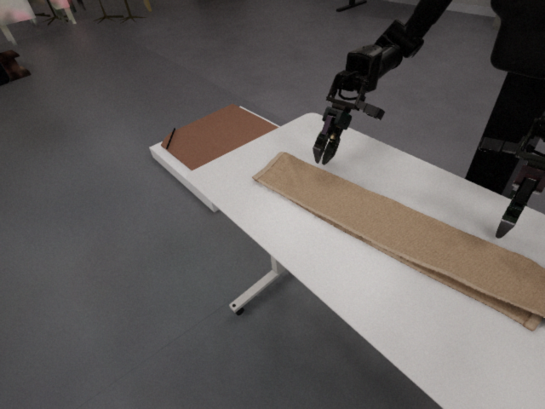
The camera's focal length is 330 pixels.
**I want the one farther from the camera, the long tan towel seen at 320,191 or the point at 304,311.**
point at 304,311

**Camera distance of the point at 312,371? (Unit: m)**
1.37

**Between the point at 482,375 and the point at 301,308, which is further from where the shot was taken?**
point at 301,308

